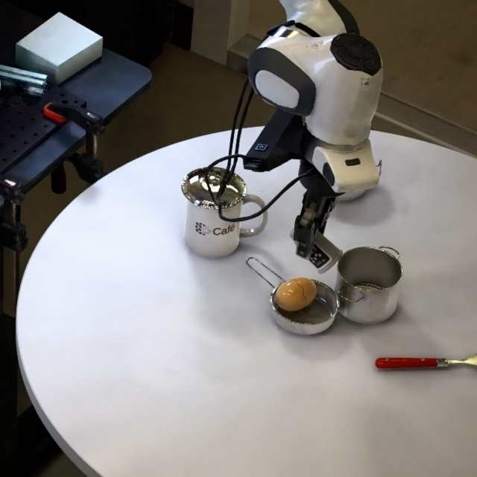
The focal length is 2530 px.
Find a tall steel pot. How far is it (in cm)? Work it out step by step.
Location: (367, 302)
Endpoints: (368, 246), (368, 323)
Span in pixels = 323 - 246 = 77 px
Real span: about 11.3 cm
Distance from the camera = focal length * real span / span in pixels = 2530 * 11.3 / 77 = 371.3 cm
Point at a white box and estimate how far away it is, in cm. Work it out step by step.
Location: (45, 50)
Endpoints: (40, 25), (75, 73)
Span in pixels = sqrt((75 - 40)^2 + (73 - 25)^2) = 59 px
Real span: about 9.7 cm
Distance from the camera = focal length * real span / span in pixels = 2530 * 9.7 / 59 = 415.9 cm
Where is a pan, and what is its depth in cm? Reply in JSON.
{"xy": [320, 305], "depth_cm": 362.2}
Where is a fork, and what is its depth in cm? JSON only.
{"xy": [399, 363], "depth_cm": 352.4}
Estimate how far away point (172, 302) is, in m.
3.62
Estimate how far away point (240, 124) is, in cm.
348.1
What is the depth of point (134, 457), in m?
3.38
